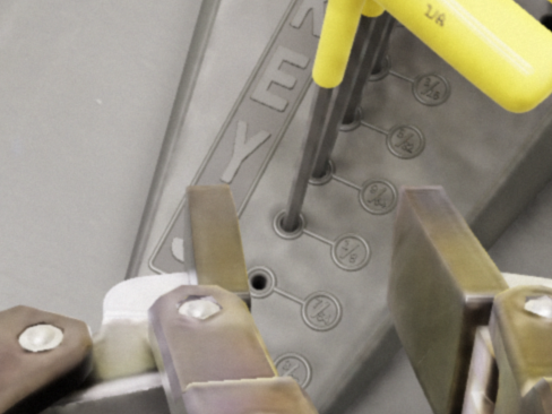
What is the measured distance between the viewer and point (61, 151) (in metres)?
0.285

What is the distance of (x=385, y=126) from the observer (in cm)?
26.9

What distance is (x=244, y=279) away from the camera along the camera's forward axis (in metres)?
0.135

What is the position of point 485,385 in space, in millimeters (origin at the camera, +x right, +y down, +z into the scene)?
(26, 22, 132)

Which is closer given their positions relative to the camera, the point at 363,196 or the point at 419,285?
the point at 419,285

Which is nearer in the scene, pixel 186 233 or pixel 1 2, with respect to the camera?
pixel 186 233

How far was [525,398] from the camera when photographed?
110mm

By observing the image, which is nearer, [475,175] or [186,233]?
[186,233]

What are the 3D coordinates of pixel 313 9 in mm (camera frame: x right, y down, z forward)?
(10, -51, 279)

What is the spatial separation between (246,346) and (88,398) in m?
0.018

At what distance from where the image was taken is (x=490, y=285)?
0.138m

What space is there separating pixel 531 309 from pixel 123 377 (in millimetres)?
49

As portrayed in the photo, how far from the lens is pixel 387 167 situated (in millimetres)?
265

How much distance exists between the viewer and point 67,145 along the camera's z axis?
0.287m

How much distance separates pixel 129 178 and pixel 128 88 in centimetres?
3.0

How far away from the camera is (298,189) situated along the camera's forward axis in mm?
242

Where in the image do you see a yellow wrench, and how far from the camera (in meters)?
(431, 3), 0.168 meters

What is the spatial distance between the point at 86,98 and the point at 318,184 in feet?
0.249
